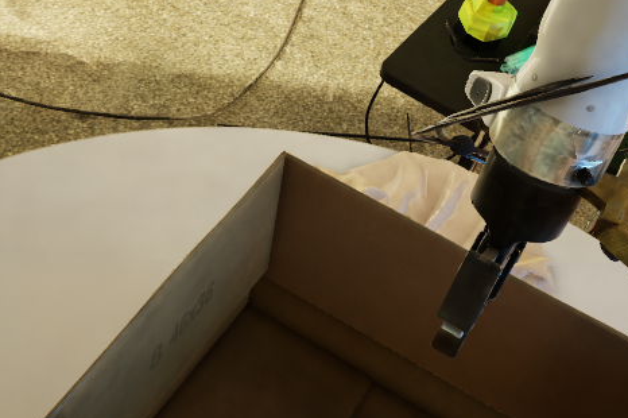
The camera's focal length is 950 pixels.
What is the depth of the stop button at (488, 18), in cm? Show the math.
Actual size ≈ 8.6 cm
Edges: (462, 5), (510, 29)
Apparent size = √((510 − 462)² + (29 − 5)²) = 54 px
Distance = focal length × actual size / apparent size = 950 × 8.6 / 54 = 151.3 cm
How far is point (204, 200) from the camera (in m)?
1.214
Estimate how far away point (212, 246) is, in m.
0.850
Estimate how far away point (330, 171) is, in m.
1.277
